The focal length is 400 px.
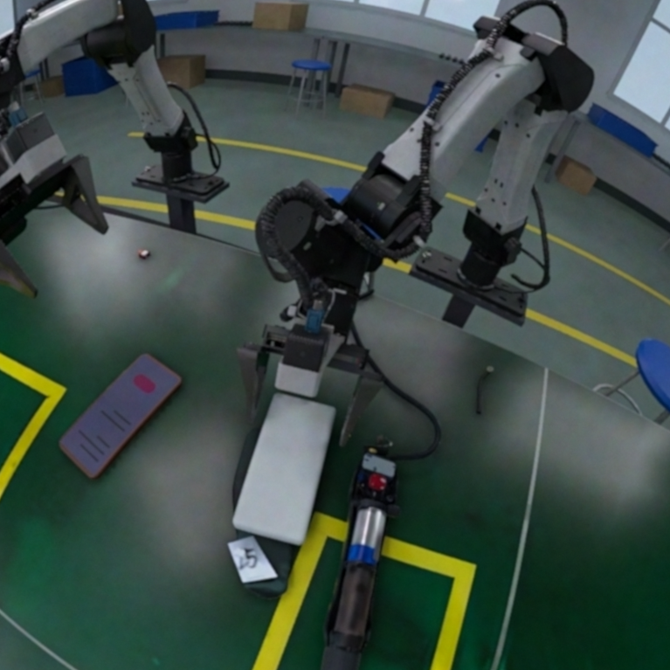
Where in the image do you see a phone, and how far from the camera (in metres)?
(118,415), 0.406 metres

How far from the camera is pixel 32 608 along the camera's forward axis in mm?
257

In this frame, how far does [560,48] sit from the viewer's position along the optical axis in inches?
10.37

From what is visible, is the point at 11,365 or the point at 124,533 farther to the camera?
the point at 11,365

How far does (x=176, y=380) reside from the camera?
446 millimetres

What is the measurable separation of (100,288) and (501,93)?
0.574 metres

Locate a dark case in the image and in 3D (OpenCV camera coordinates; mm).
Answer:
(259, 561), at (-75, 204, 324)

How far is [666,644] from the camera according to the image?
0.274 m

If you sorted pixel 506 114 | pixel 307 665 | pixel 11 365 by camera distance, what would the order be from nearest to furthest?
pixel 307 665, pixel 506 114, pixel 11 365

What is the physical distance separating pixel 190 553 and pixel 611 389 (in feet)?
4.274

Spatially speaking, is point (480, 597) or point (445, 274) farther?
point (445, 274)

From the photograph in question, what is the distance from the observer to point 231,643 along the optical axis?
0.909 ft

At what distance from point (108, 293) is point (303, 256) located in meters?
0.377

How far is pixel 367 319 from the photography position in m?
0.560

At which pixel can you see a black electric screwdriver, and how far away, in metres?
[370,494], 0.370 metres

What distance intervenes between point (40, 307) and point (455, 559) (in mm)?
666

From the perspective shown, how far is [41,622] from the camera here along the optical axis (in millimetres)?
251

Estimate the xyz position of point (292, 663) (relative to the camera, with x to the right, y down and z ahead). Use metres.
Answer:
(-0.047, 0.288, 0.271)

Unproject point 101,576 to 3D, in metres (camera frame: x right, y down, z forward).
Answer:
(-0.239, 0.219, 0.298)

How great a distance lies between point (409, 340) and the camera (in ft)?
1.789
